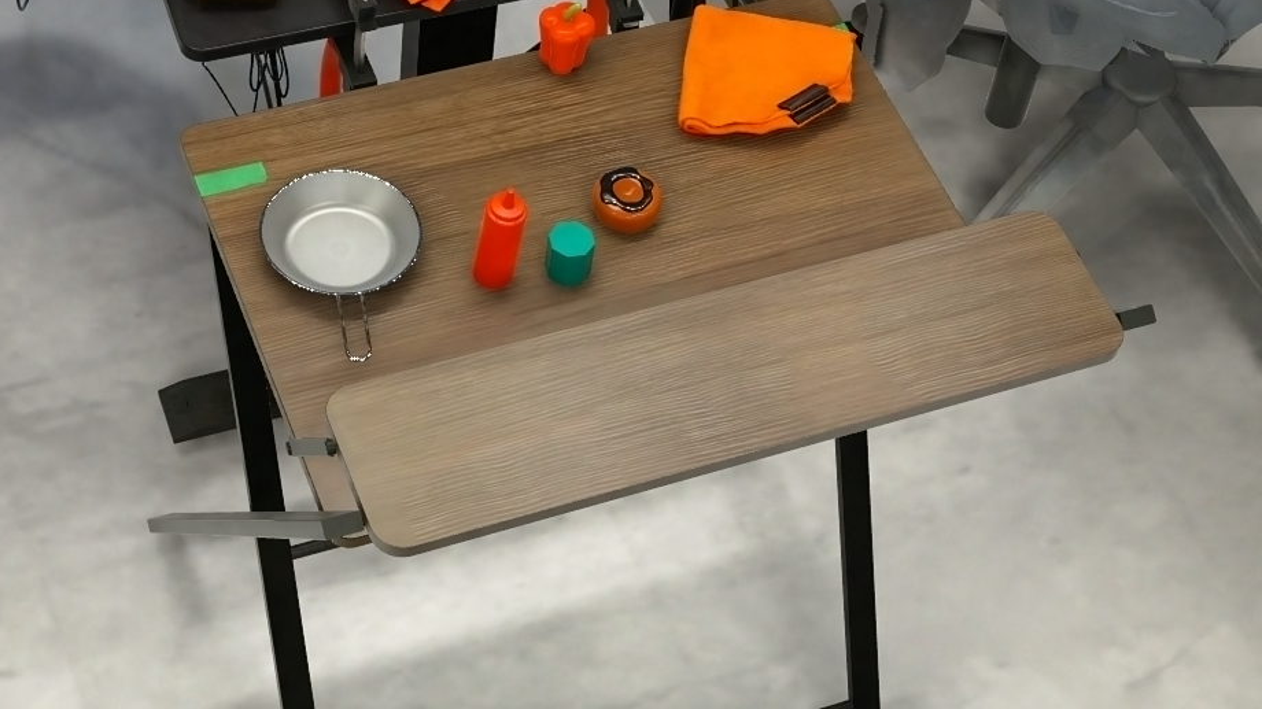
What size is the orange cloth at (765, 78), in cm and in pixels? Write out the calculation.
Physical size ≈ 15.3 cm
Opposite edges: (683, 68), (851, 89)
Apparent size = √((851 - 683)² + (89 - 68)²) = 169 px
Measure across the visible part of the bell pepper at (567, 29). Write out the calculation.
Physical size ≈ 6.4 cm
Opposite edges: (567, 1), (567, 72)
Apparent size = 72 - 1 = 71 px
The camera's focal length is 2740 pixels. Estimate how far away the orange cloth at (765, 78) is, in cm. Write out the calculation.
Depth = focal length · physical size / apparent size = 2740 · 15.3 / 169 = 248.1 cm
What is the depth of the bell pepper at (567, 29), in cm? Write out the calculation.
Depth = focal length · physical size / apparent size = 2740 · 6.4 / 71 = 247.0 cm
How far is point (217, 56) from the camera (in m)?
2.468
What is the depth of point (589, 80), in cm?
248.0
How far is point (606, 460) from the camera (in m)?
2.054
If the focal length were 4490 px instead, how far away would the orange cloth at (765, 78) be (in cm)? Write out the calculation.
Depth = focal length · physical size / apparent size = 4490 · 15.3 / 169 = 406.5 cm
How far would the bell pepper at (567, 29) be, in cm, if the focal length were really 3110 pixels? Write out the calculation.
Depth = focal length · physical size / apparent size = 3110 · 6.4 / 71 = 280.3 cm
